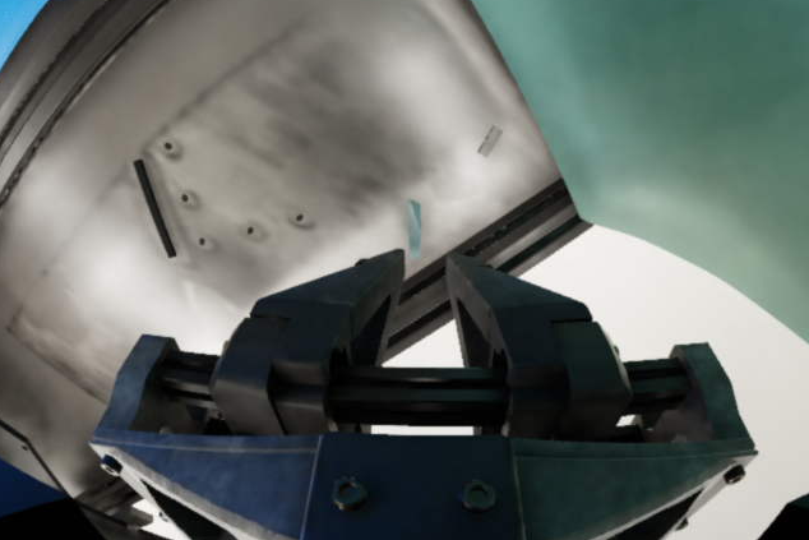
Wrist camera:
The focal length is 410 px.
Pixel (536, 175) — depth?
1. 87.0 centimetres
2. 18.2 centimetres
3. 190.1 centimetres
4. 39.8 centimetres
2
Please report the left/right offset of pixel (392, 212) from the gripper.
left by 1.4 centimetres
Estimate the distance between the camera and pixel (392, 212).
1. 16.9 centimetres
2. 34.7 centimetres
3. 71.3 centimetres
4. 8.2 centimetres
1
How much reach is still needed along the approach axis to get level with pixel (411, 21)?
1. 3.4 centimetres
2. 1.7 centimetres
2
In this wrist-cam shot, is pixel (536, 175) on the left or the right side of the fingers?
1. left
2. right
2
